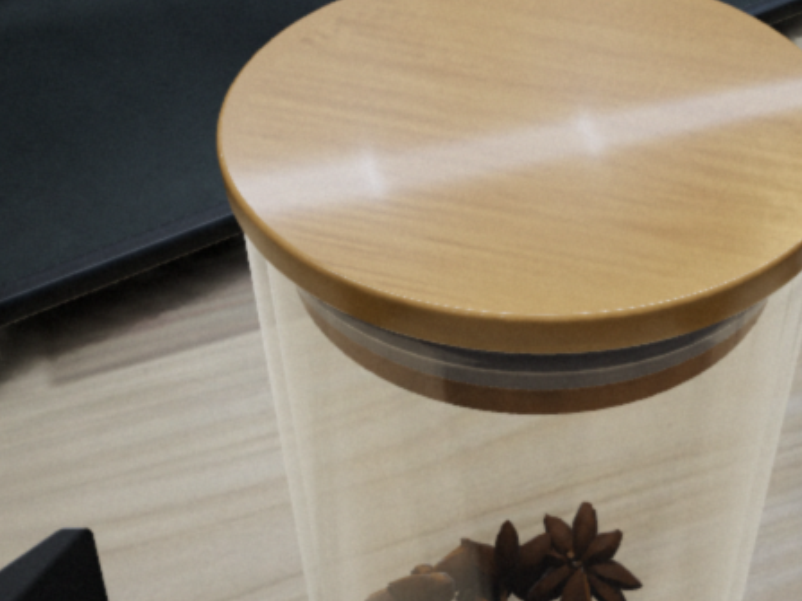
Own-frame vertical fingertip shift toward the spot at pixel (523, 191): Up.
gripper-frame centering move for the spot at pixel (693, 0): Right 23 mm, up 43 mm.
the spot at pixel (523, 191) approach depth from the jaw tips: 13 mm.
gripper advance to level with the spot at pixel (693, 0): 53 mm.
